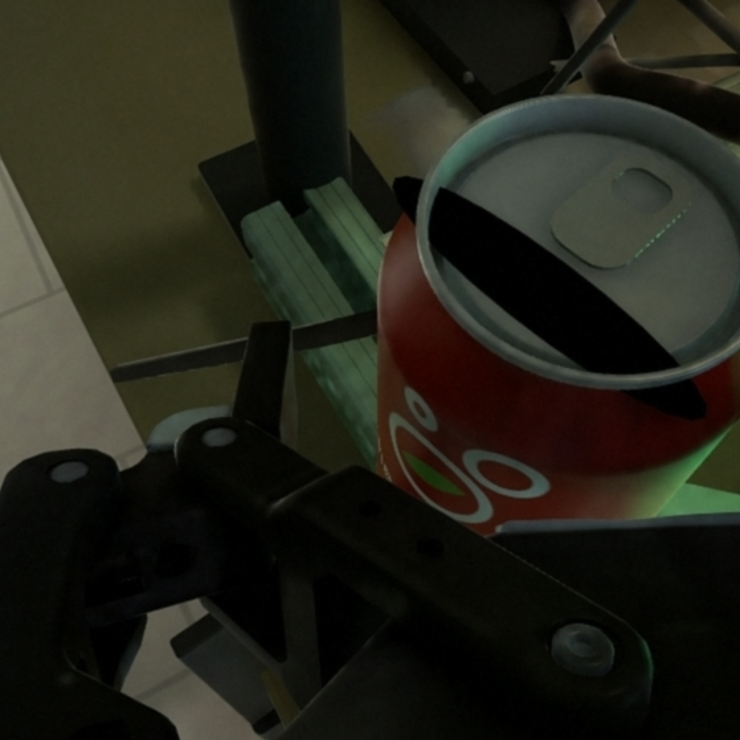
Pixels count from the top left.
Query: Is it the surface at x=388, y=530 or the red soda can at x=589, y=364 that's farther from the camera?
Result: the red soda can at x=589, y=364
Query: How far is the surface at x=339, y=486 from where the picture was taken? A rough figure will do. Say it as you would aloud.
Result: ten centimetres
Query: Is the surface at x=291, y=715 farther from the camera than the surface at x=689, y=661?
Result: yes
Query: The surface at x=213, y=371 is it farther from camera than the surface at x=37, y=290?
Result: no
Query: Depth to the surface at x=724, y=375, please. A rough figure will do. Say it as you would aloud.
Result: twelve centimetres
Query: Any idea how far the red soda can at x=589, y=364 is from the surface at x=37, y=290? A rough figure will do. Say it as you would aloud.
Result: one hundred twenty-eight centimetres
